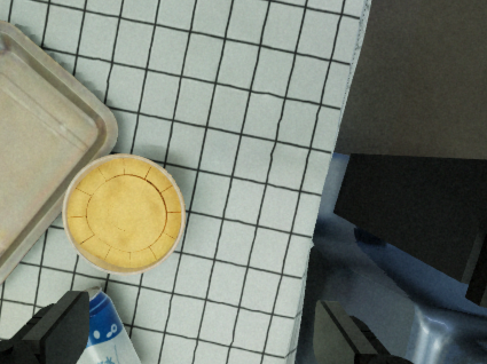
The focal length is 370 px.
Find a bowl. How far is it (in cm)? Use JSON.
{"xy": [116, 269], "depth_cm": 36.1}
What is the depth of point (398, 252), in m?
0.801
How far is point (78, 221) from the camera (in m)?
0.358
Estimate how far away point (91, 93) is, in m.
0.382
